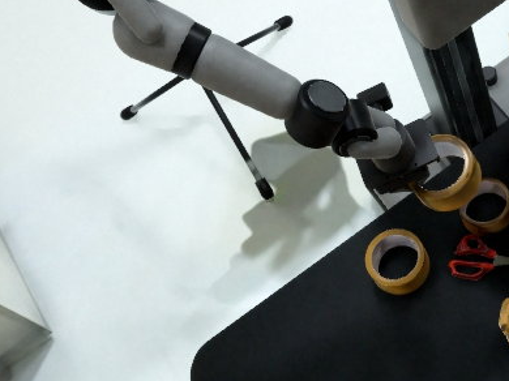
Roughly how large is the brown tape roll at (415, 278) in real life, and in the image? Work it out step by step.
Real size ≈ 10.5 cm
Opposite edges: (382, 232), (412, 292)
Apparent size = sqrt((412 - 382)^2 + (292 - 232)^2) = 67 px
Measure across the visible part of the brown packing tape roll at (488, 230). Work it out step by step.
Real size ≈ 8.7 cm
Opposite edges: (472, 232), (506, 188)
Apparent size = sqrt((506 - 472)^2 + (232 - 188)^2) = 56 px
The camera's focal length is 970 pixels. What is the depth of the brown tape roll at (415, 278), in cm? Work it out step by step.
Depth = focal length * real size / apparent size = 970 * 10.5 / 67 = 152.0 cm
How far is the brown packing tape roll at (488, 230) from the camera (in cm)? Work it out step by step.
Depth = focal length * real size / apparent size = 970 * 8.7 / 56 = 150.7 cm
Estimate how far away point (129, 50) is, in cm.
109.0
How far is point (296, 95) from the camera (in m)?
1.108
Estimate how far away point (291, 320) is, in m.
1.579
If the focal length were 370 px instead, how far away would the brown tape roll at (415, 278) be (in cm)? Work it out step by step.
Depth = focal length * real size / apparent size = 370 * 10.5 / 67 = 58.0 cm
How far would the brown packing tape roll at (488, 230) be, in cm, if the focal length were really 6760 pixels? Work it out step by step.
Depth = focal length * real size / apparent size = 6760 * 8.7 / 56 = 1050.2 cm
